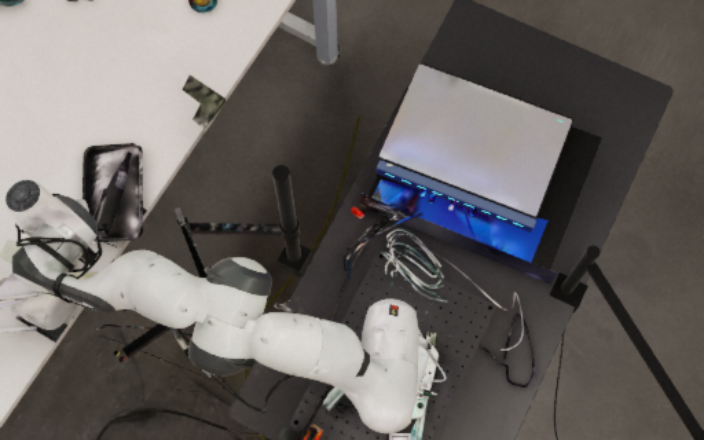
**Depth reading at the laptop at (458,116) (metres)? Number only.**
2.41

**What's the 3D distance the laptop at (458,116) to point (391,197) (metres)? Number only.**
0.25

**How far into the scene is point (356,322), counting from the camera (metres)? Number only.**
2.36

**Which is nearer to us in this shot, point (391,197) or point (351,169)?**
point (391,197)

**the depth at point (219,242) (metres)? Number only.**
3.23

